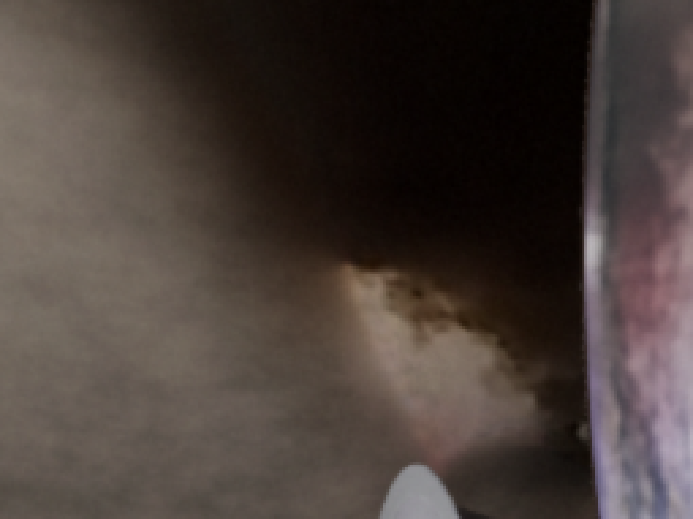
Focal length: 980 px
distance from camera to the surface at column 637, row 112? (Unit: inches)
~14.1 inches
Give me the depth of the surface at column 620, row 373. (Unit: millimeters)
~354 millimeters
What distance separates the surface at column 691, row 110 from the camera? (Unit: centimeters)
~34.6 centimeters
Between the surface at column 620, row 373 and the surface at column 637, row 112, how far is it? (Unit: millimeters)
~98 millimeters
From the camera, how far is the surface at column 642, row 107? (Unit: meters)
~0.358 meters
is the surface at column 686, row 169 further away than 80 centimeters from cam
no
